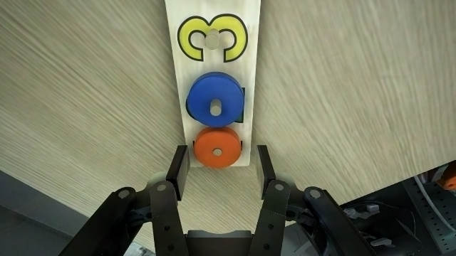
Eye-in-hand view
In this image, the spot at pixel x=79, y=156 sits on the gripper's left.
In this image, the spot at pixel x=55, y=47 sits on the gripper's left.
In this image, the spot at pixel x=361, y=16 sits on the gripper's right.
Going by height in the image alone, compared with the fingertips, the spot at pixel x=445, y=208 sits lower.
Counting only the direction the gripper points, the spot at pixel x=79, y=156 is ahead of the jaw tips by 1.5 cm.
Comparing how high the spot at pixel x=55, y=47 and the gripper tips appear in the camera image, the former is higher.
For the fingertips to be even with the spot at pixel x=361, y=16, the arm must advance 1.8 cm.
